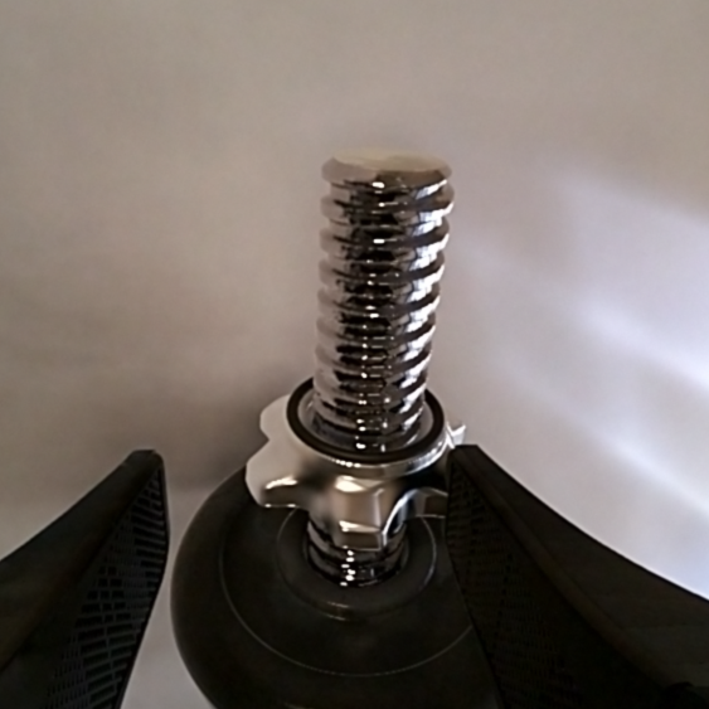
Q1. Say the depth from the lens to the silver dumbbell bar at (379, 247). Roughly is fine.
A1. 4 inches

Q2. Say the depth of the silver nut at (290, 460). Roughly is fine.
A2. 5 inches

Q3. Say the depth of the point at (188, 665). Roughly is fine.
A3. 5 inches

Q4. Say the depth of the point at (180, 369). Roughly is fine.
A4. 6 inches

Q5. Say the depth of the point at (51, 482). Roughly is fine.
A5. 6 inches

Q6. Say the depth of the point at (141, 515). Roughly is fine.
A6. 4 inches

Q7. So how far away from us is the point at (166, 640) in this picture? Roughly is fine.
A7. 8 inches

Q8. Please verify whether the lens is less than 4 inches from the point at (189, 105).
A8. No

